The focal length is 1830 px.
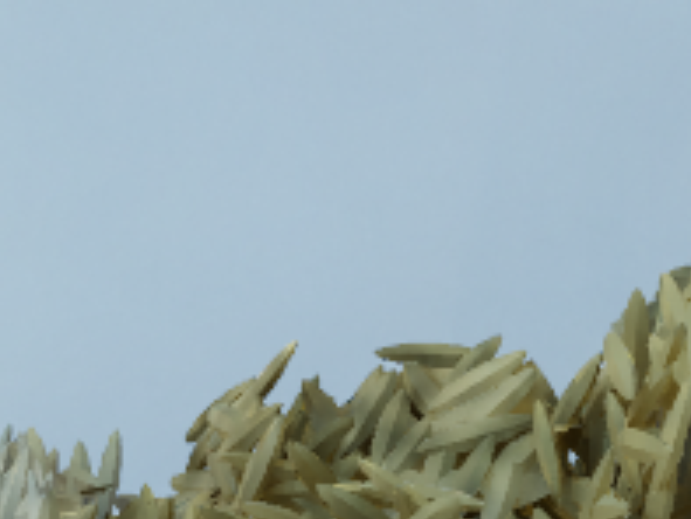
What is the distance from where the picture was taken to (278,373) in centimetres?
13.1

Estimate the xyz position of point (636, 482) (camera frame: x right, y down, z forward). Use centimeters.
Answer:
(2.0, 1.5, 12.3)

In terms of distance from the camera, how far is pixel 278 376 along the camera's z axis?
0.429 ft

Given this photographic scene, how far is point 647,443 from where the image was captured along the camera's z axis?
118 millimetres

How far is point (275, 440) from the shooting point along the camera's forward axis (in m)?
0.123

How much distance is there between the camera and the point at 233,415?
0.128m

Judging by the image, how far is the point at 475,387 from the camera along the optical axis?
131mm

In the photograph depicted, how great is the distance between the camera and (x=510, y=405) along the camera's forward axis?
130 mm

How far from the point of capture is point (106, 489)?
12.9 centimetres

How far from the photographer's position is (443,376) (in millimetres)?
135
